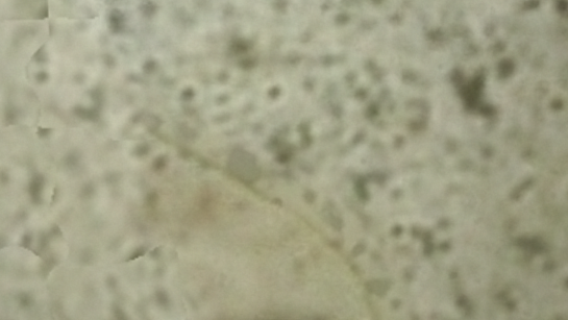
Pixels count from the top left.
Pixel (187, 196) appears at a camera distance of 33.5cm.
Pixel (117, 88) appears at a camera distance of 32.9cm.
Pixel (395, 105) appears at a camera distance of 33.1cm.
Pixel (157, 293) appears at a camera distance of 34.0cm.
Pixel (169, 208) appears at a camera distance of 33.5cm.
